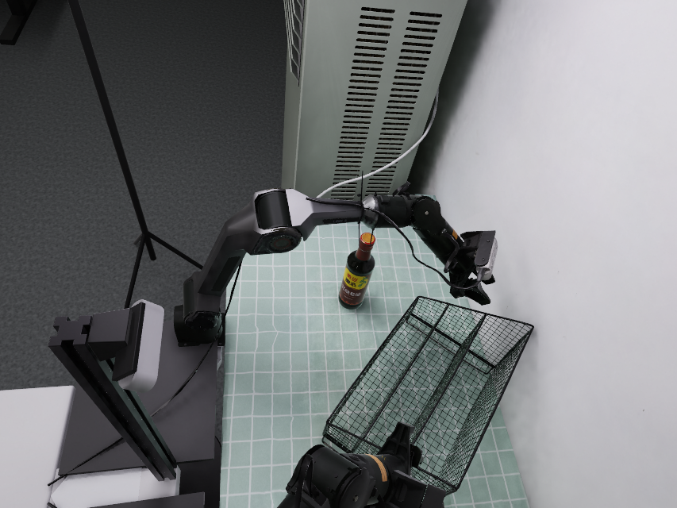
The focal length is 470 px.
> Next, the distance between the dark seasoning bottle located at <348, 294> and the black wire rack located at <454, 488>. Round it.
49 centimeters
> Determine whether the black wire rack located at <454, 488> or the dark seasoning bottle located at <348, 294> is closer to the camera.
The black wire rack
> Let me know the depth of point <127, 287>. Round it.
195 centimeters
